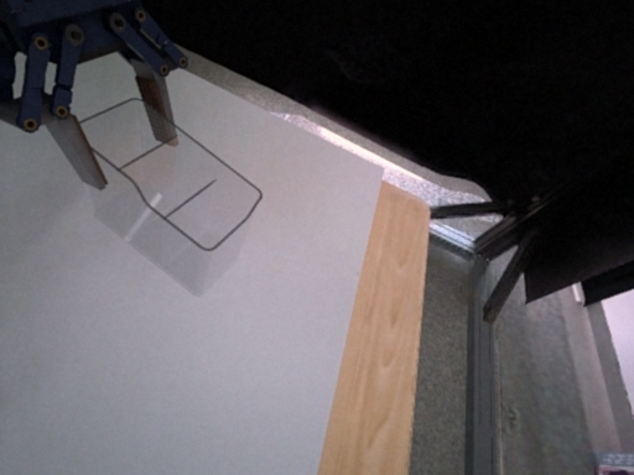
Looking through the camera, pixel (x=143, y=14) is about nine inches away.
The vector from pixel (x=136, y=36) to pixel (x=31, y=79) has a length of three inches.
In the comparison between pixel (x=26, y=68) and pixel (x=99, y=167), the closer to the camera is pixel (x=26, y=68).
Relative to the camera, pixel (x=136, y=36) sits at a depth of nine inches.
